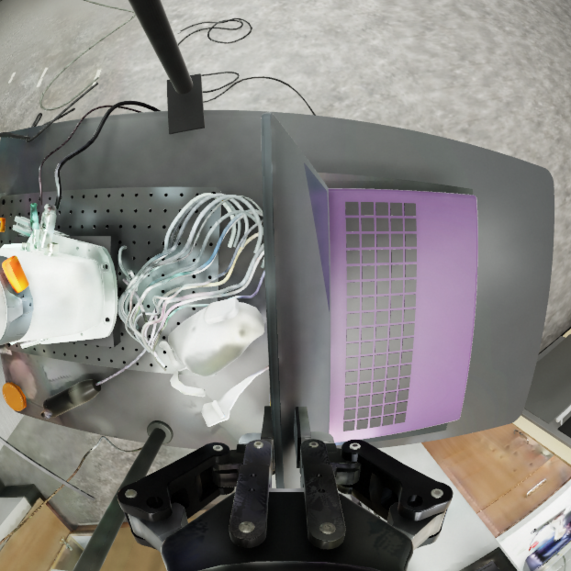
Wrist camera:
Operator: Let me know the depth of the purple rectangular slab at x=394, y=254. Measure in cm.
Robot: 37.2 cm
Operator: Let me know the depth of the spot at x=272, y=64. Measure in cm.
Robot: 123.4 cm
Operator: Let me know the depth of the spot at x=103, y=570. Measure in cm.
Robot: 101.3 cm
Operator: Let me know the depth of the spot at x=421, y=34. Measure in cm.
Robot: 126.4 cm
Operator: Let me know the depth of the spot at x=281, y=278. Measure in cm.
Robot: 14.7 cm
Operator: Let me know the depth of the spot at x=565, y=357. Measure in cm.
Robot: 127.7 cm
